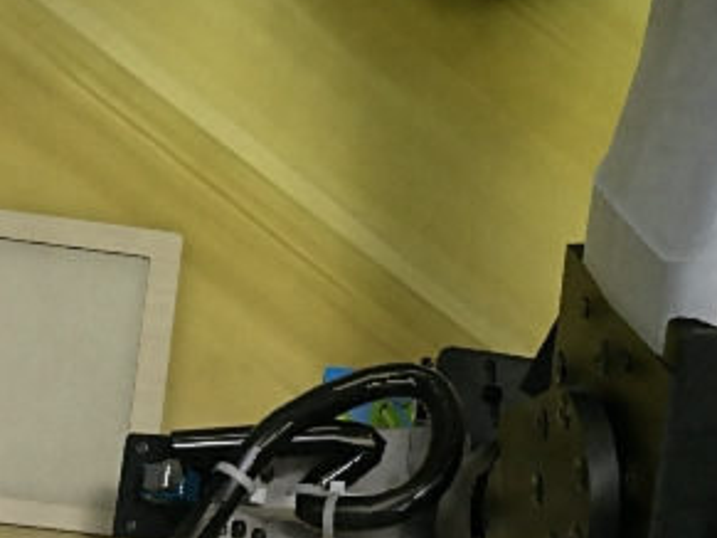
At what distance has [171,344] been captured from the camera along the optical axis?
1.916 feet

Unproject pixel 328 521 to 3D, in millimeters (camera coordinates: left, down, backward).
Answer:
(8, 65, -438)

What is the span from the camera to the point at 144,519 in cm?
45.8

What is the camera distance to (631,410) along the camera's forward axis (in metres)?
0.29

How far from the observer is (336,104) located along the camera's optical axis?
62.5 cm

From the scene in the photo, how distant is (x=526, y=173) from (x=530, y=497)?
310 millimetres

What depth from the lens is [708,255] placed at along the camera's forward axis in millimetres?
272

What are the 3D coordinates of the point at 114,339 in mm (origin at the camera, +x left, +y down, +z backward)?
(83, 24, -578)

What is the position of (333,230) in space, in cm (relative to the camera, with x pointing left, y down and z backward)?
(0.9, -1.4, -60.9)

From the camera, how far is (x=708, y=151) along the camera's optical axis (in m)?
0.27

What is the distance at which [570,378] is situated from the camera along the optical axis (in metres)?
0.33

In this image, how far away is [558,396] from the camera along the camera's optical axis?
313 mm

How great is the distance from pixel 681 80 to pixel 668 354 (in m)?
0.04

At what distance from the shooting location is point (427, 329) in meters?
0.60

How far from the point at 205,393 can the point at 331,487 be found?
14.3 centimetres
